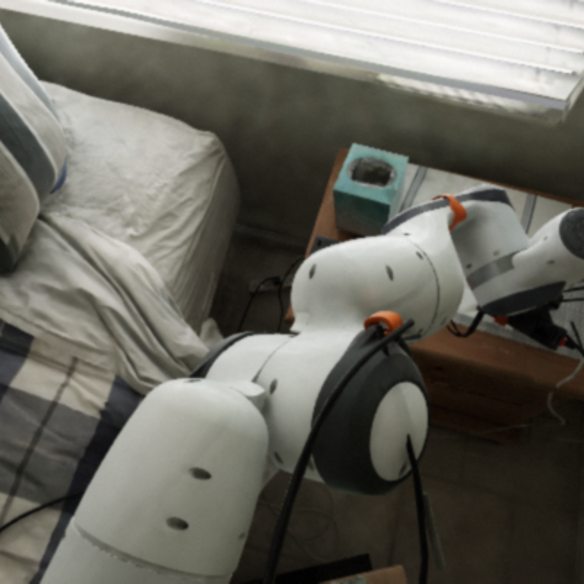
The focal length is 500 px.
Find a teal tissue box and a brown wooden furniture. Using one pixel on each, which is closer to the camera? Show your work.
Teal tissue box: pixel (355, 203), depth ≈ 92.2 cm
Brown wooden furniture: pixel (448, 396), depth ≈ 125.9 cm
Depths: 92.2 < 125.9
Closer: teal tissue box
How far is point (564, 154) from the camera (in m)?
1.04
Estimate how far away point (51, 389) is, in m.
0.85
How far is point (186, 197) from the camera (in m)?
1.04
